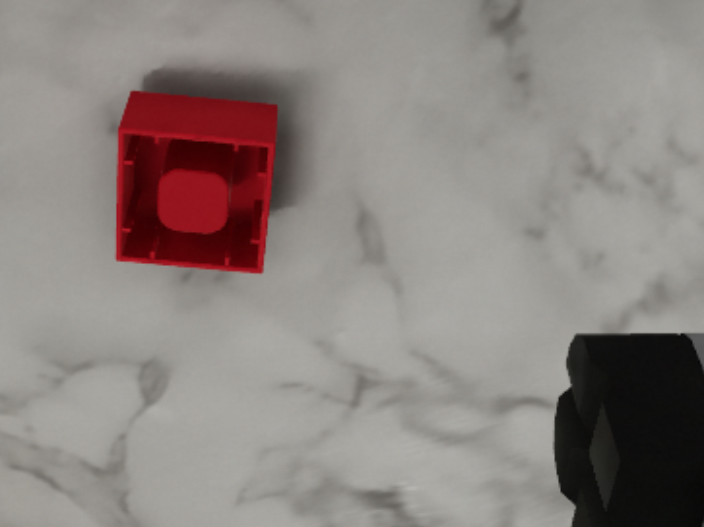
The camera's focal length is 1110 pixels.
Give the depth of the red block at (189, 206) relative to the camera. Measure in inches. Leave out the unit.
9.0
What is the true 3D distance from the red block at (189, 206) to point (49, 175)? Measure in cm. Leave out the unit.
4.2
